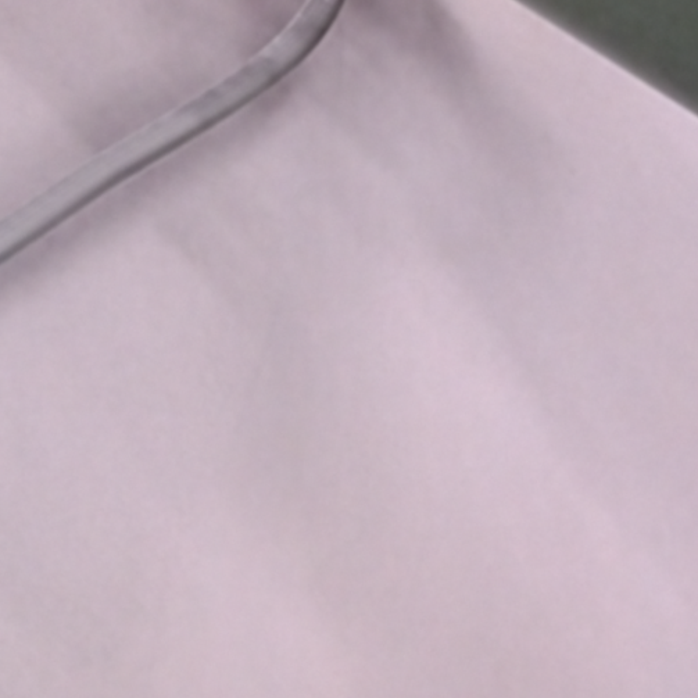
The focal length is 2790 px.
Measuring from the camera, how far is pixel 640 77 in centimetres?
50.0

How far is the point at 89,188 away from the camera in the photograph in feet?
1.72

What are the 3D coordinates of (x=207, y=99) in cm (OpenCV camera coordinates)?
(-2.8, -5.0, 55.5)

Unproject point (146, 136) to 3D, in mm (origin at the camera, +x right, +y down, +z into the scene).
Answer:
(-39, -41, 539)

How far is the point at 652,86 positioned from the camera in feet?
1.64

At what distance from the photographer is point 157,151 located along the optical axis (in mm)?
540

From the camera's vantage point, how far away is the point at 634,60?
0.50 meters

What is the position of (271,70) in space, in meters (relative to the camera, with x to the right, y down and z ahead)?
(-0.016, -0.057, 0.569)

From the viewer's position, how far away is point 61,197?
51.8 cm

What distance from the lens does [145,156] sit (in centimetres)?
53.7

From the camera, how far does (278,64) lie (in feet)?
1.87

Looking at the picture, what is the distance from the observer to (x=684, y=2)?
1.581 ft
